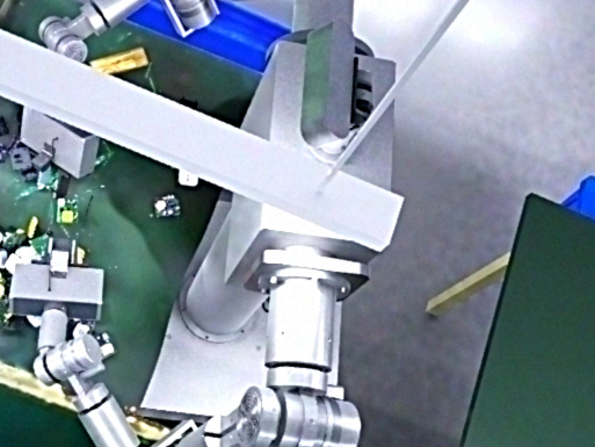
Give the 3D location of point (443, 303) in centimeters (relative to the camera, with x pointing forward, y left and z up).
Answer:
(253.6, -42.8, -23.8)

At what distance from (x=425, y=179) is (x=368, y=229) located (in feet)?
6.093

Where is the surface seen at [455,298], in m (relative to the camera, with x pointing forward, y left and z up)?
(2.477, -0.450, -0.219)

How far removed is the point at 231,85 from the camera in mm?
1903

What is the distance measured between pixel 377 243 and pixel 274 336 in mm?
251

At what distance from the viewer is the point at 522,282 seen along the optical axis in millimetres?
1924

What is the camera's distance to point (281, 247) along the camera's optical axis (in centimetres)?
119.5

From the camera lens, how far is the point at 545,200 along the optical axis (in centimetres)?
201.0

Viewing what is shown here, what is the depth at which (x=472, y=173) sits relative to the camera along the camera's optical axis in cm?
284.1

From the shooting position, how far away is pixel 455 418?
8.354 ft

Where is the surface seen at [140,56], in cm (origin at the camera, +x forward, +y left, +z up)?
(186.8, 34.2, 36.3)

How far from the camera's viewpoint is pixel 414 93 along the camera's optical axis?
9.468ft

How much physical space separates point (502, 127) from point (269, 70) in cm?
182.1

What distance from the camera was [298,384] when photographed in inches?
44.00

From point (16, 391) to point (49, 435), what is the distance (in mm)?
106

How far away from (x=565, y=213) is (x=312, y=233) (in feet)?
3.465

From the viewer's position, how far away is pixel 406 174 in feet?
9.113
